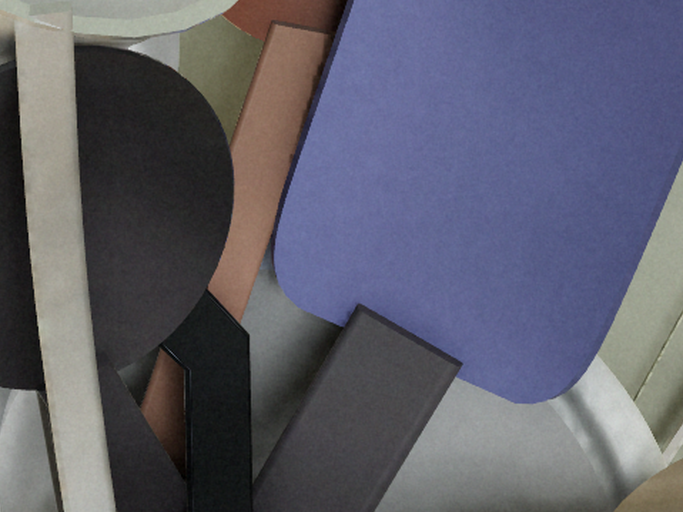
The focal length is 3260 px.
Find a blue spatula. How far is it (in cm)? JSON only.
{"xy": [551, 90], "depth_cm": 60.2}
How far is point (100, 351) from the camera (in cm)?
59.1
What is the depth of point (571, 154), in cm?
60.6
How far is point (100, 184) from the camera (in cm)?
56.0
